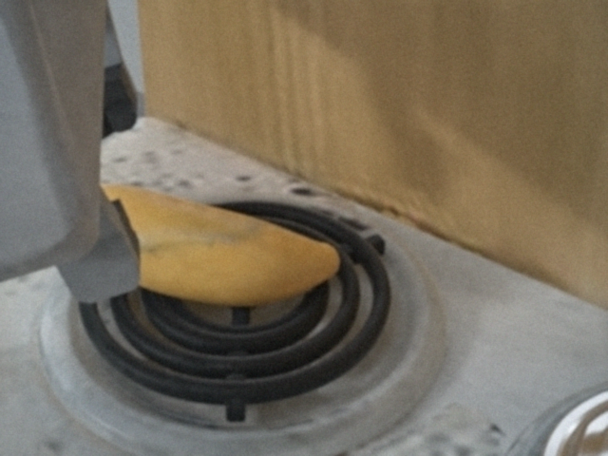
Estimate how far from the lens pixel (192,91) is. In cm, please. Roughly is fine. Leave out the unit. 46
I'd like the distance from the camera to the yellow banana seen at (228,264). In cm, please. Roughly is fine. Leave out the unit. 34
By how much does the camera's distance to pixel (326,35) exceed its distance to pixel (582,47)? In cm, please. Roughly is fine. Leave out the unit. 6
Estimate the extra distance from the camera to pixel (359,47) compared with pixel (548,424). In cm, please. Roughly is fine. Leave out the unit. 6
Distance, pixel (582,47) to the yellow banana seen at (228,264)? In cm, please. Roughly is fine. Leave out the unit. 12
Find the distance between pixel (212,94) and the camera. In cm, please. Roughly is fine. Leave out the unit. 45
Quick one: depth of pixel (177,288)? In cm, please. Roughly is fine. Leave out the unit. 35
dist pixel (192,91) to pixel (212,94)? In cm, please. Roughly is fine. Leave out the unit. 1
